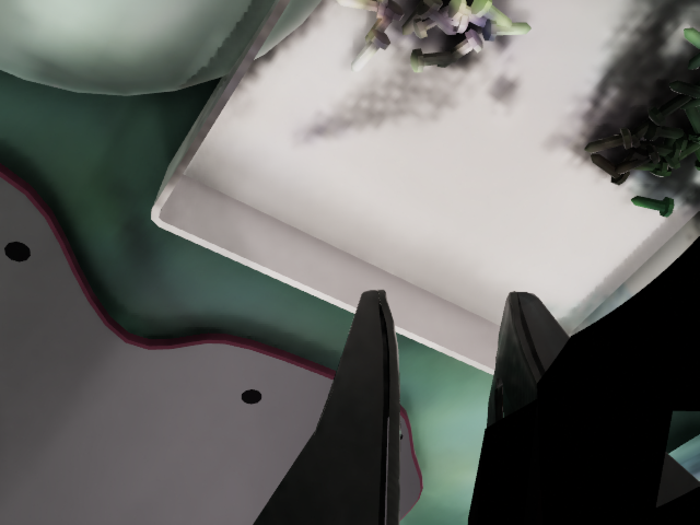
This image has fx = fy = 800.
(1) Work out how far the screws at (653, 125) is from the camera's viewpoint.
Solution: 16.7 centimeters
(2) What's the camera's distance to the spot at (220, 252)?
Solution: 16.1 centimeters
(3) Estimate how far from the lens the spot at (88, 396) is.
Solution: 20.1 centimeters
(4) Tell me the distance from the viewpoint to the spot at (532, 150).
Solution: 17.3 centimeters
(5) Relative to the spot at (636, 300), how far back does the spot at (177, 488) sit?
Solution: 20.9 centimeters
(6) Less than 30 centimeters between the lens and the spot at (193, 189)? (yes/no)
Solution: Yes
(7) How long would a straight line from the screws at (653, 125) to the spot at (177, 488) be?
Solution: 15.6 centimeters
